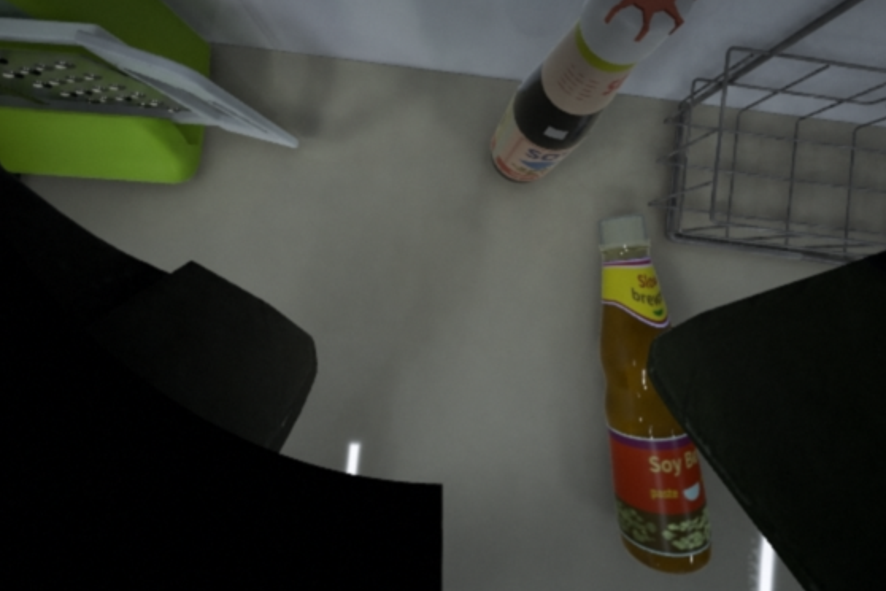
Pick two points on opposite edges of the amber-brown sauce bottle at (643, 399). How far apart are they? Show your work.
Physical size: about 20.6 cm
Opposite edges: (617, 243), (672, 573)
Apparent size = sqrt((672 - 617)^2 + (573 - 243)^2) = 335 px
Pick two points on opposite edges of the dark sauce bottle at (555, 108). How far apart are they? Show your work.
Physical size: about 4.4 cm
Opposite edges: (521, 82), (588, 134)
Apparent size = sqrt((588 - 521)^2 + (134 - 82)^2) = 85 px
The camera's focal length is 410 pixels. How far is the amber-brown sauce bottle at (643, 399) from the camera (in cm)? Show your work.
Depth = focal length * physical size / apparent size = 410 * 20.6 / 335 = 25.2 cm
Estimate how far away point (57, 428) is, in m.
0.01
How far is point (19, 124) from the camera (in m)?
0.26
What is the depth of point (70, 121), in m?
0.26
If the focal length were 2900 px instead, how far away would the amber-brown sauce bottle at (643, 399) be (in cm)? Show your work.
Depth = focal length * physical size / apparent size = 2900 * 20.6 / 335 = 178.3 cm
